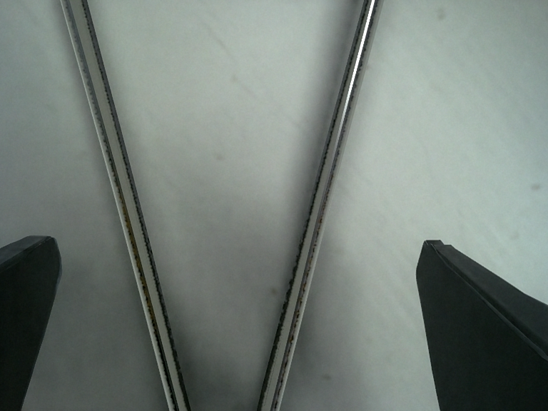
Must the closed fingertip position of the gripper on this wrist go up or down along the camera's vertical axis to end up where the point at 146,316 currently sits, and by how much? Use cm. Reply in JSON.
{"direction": "down", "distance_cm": 2.4}

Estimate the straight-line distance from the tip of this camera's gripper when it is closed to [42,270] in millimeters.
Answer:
41

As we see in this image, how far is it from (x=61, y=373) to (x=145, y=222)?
57mm

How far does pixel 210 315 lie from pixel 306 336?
0.107 ft

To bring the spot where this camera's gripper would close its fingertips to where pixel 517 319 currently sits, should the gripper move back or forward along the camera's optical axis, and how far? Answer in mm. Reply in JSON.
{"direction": "back", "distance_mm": 44}

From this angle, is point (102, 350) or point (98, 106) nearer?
point (98, 106)

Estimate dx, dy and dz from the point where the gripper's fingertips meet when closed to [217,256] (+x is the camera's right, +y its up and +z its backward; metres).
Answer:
(-0.009, -0.008, -0.070)

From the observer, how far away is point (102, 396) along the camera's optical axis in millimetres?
216

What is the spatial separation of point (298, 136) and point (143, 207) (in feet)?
0.181

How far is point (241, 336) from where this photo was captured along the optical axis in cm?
21.6

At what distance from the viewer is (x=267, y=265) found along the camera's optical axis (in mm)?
215

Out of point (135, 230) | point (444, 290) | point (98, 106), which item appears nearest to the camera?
point (444, 290)

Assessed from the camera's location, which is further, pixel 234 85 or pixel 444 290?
pixel 234 85

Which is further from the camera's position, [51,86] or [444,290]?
[51,86]

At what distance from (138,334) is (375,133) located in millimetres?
101

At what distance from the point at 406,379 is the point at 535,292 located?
2.04 inches

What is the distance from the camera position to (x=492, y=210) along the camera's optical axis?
21.6 cm

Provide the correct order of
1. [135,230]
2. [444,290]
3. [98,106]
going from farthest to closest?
[135,230] > [98,106] > [444,290]

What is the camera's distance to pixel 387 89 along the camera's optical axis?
0.213 m

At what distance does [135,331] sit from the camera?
0.215 metres

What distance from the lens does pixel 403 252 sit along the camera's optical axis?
216 mm

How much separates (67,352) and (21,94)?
0.084 m

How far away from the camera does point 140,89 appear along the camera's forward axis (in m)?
0.211

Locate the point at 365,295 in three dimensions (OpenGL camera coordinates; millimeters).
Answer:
(30, -30, -217)

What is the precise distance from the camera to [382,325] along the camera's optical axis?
0.713ft

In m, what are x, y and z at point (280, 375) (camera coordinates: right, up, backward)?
(0.002, -0.050, -0.192)

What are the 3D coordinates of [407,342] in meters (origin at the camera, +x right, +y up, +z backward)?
(0.044, -0.045, -0.218)
